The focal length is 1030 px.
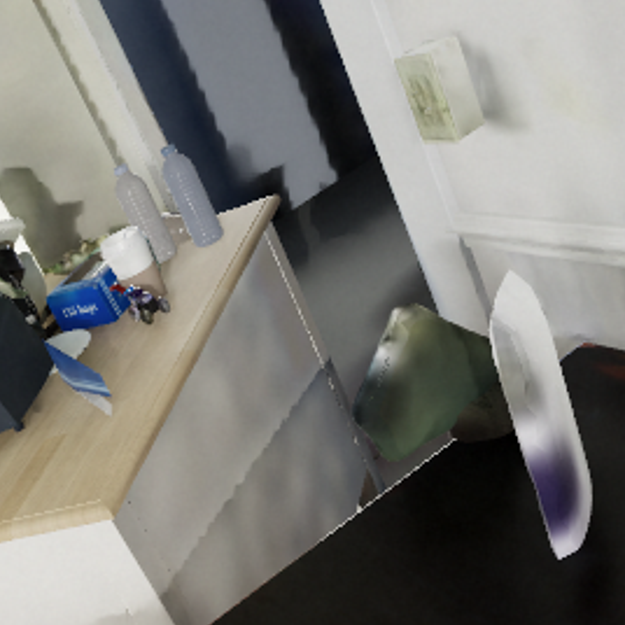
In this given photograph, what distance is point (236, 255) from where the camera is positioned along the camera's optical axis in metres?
1.942

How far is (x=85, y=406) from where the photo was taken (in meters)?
1.590

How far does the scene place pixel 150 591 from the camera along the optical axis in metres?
1.376

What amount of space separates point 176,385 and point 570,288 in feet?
1.886

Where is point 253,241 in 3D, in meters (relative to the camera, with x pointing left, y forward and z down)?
(0.117, 1.993, -0.129)

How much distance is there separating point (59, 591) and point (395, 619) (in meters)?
0.580

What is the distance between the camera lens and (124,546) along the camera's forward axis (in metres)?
1.344

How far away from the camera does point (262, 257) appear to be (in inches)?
82.56

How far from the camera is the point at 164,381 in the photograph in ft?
5.105

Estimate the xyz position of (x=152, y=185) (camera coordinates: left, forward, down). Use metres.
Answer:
(0.380, 2.462, -0.292)

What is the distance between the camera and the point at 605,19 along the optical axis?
1164 millimetres

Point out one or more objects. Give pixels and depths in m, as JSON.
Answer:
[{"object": "water bottle", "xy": [173, 164], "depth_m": 1.989}]

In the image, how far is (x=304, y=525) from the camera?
1940 mm
